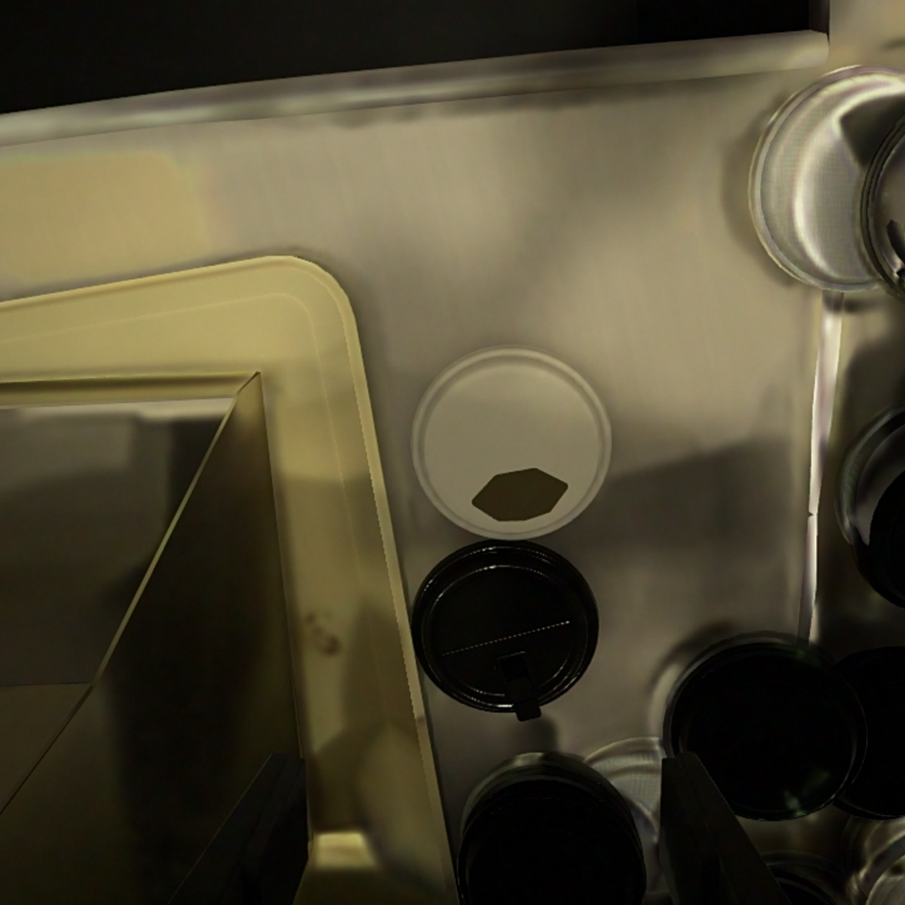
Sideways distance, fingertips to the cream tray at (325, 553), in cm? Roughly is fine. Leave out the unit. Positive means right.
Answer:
-7
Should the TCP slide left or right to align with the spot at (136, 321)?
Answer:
left
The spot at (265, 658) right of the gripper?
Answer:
no
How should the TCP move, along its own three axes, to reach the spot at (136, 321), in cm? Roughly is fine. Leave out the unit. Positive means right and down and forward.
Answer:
(-15, -10, 24)
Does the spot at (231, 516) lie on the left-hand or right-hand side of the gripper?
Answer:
left
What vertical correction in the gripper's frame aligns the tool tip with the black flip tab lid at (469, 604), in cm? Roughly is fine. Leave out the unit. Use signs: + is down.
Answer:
3
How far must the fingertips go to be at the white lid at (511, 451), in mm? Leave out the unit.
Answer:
253
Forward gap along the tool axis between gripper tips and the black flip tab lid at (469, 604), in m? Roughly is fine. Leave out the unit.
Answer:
0.27
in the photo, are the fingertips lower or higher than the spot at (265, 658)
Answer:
lower
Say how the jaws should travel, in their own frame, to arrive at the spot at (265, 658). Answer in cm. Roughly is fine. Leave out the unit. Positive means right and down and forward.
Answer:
(-9, 4, 22)
